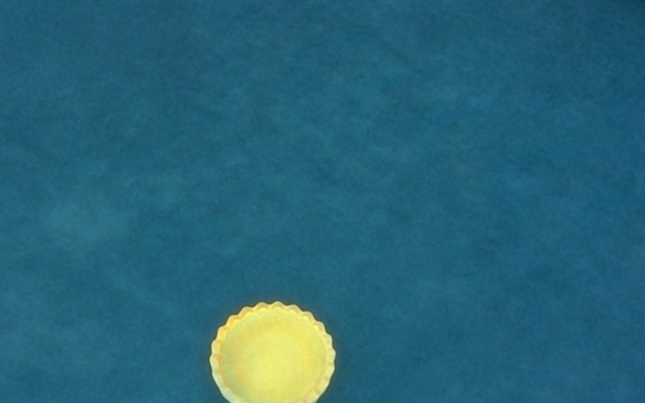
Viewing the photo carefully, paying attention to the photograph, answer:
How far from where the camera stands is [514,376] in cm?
41.0

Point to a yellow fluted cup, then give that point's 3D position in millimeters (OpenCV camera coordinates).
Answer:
(263, 376), at (-23, 66, 392)

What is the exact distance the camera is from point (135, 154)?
0.464m

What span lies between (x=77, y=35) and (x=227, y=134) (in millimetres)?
95

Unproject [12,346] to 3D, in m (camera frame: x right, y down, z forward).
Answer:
(-0.122, 0.057, 0.407)

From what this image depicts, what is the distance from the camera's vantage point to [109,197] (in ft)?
1.477

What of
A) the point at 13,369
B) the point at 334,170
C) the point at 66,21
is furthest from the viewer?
the point at 66,21

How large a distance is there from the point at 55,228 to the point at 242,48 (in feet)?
0.429

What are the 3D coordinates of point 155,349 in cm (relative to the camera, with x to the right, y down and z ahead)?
(-6.6, 5.9, 40.9)

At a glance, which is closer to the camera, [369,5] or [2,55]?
[2,55]

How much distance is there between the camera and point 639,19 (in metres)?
0.532

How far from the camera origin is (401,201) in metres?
0.457

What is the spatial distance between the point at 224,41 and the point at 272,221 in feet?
0.356

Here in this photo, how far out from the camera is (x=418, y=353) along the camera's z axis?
414 mm

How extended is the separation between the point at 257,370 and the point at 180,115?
141 millimetres

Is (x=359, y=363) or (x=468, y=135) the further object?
(x=468, y=135)

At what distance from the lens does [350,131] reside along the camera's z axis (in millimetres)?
479

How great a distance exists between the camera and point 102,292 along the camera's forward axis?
0.423 m
